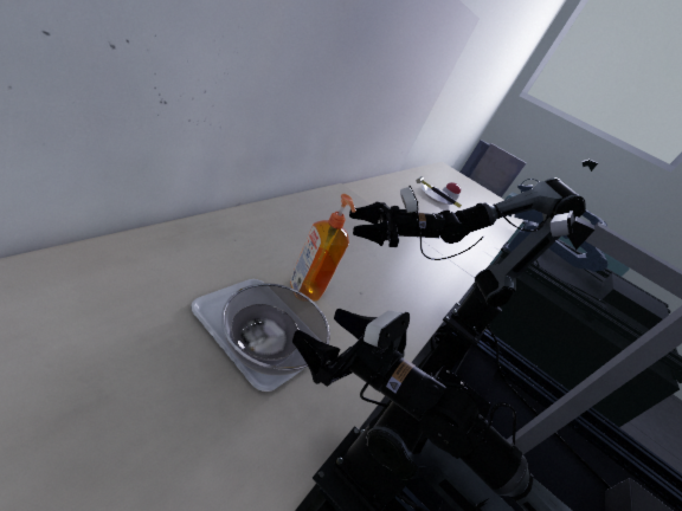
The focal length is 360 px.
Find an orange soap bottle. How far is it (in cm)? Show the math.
Pixel: (307, 280)
Opposite edges: (308, 236), (343, 254)
Span in pixels = √((343 - 308)² + (254 - 236)²) = 39 px
Real span ≈ 9.5 cm
Depth = focal length × real span / span in pixels = 360 × 9.5 / 39 = 87.7 cm
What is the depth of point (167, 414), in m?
0.579
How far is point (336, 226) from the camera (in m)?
0.808
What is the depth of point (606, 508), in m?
0.755
